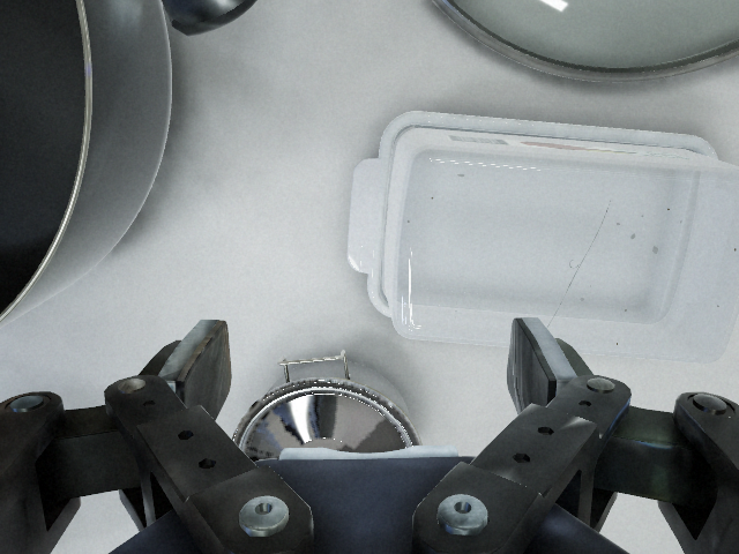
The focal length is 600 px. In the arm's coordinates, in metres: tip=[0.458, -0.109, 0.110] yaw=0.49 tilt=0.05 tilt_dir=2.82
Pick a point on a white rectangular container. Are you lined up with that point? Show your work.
White rectangular container: at (364, 177)
Where the gripper would land: (377, 247)
Gap right in the picture ~ -0.006 m
Gap up in the picture ~ 0.034 m
Picture right, in the arm's axes = (cos(yaw), sin(yaw)) = (cos(0.49), sin(0.49)) = (0.882, 0.471)
Picture up, in the arm's axes = (-sin(yaw), cos(yaw)) = (-0.471, 0.882)
Move = gap right * picture right + gap up * picture up = -0.006 * (0.882, 0.471) + 0.034 * (-0.471, 0.882) = (-0.021, 0.027) m
Goal = tip + move = (0.458, -0.109) + (-0.021, 0.027) = (0.437, -0.082) m
Length of the move = sqrt((-0.021)**2 + 0.027**2) = 0.034 m
Lined up (within 0.02 m)? 0.034 >= 0.02, so no
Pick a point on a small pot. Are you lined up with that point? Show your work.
Small pot: at (336, 372)
Where the gripper would land: (377, 247)
Gap right in the picture ~ -0.020 m
Gap up in the picture ~ -0.067 m
Picture right, in the arm's axes = (cos(yaw), sin(yaw)) = (cos(0.49), sin(0.49)) = (0.882, 0.471)
Picture up, in the arm's axes = (-sin(yaw), cos(yaw)) = (-0.471, 0.882)
Move = gap right * picture right + gap up * picture up = -0.020 * (0.882, 0.471) + (-0.067) * (-0.471, 0.882) = (0.014, -0.069) m
Goal = tip + move = (0.458, -0.109) + (0.014, -0.069) = (0.472, -0.178) m
Length of the move = sqrt(0.014**2 + (-0.069)**2) = 0.070 m
Lined up (within 0.02 m)? 0.070 >= 0.02, so no
